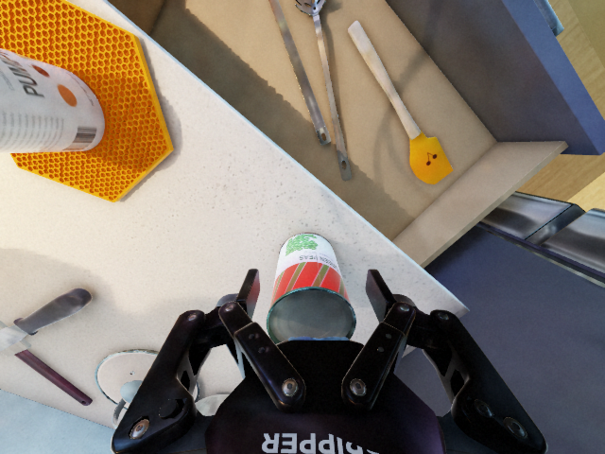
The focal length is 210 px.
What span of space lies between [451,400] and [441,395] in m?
0.264

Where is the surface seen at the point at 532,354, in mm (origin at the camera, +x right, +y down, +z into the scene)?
(266, 147, 239)

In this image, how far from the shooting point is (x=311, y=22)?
1.096 feet

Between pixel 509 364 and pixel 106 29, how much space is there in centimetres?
54.4

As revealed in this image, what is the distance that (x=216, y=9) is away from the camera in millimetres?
327

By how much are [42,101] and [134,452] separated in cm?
23.5

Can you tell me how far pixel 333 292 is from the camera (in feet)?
0.526

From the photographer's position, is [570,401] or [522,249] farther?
[522,249]

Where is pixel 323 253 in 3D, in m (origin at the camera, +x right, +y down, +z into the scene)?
(0.023, 0.029, 0.219)

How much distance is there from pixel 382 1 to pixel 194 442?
1.727ft

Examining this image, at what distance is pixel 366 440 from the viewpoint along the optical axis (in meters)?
0.067

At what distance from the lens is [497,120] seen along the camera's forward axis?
1.185ft

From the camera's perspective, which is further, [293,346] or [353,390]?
[293,346]

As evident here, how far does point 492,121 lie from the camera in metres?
0.371

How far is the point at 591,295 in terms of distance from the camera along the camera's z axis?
0.232 meters

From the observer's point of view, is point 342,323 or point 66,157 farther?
point 66,157

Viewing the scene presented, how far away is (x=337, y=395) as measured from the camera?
7.9cm
